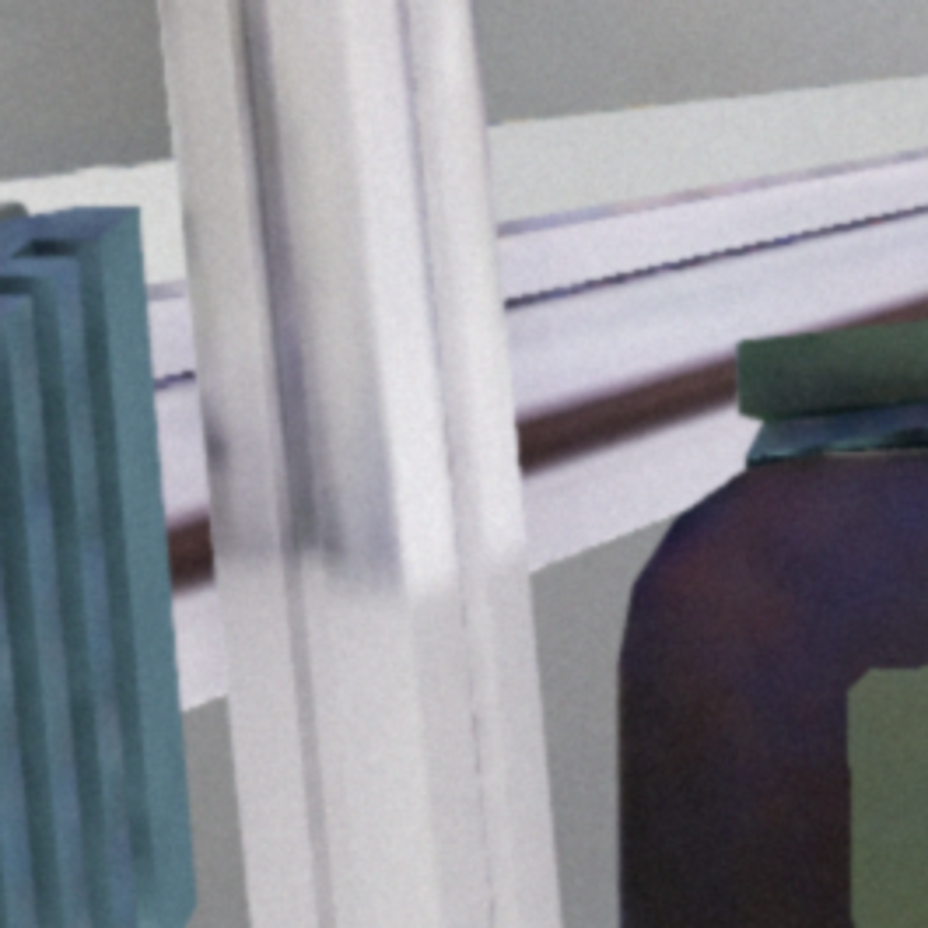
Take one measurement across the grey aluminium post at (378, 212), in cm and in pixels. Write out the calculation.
Actual size ≈ 6.0 cm
Endpoints: (182, 231), (493, 202)
Apparent size = √((493 - 182)² + (231 - 202)²) = 312 px
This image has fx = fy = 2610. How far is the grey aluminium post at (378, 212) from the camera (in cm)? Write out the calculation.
Distance = focal length × actual size / apparent size = 2610 × 6.0 / 312 = 50.2 cm
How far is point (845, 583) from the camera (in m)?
0.112
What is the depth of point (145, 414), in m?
0.082
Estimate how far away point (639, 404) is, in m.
0.684
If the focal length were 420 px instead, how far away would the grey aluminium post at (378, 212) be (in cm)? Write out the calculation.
Distance = focal length × actual size / apparent size = 420 × 6.0 / 312 = 8.1 cm
